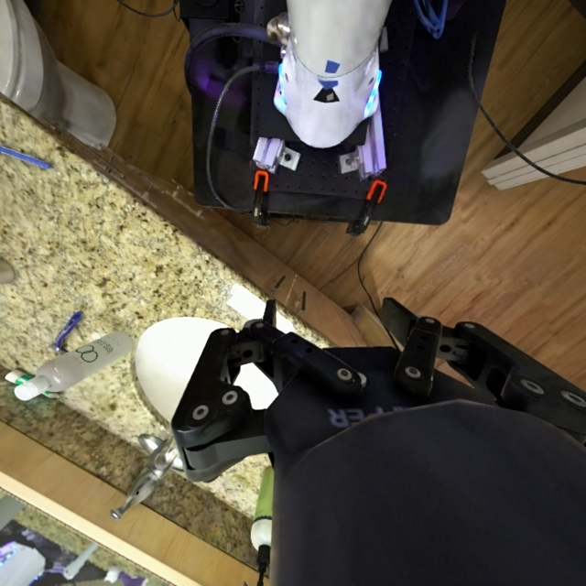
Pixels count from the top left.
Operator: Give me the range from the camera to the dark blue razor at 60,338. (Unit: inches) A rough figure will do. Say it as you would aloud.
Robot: Seventeen inches
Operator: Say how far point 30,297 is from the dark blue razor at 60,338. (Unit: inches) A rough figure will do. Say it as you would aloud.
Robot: Five inches
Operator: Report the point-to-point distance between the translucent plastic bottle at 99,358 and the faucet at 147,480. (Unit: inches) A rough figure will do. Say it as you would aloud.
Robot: Twelve inches
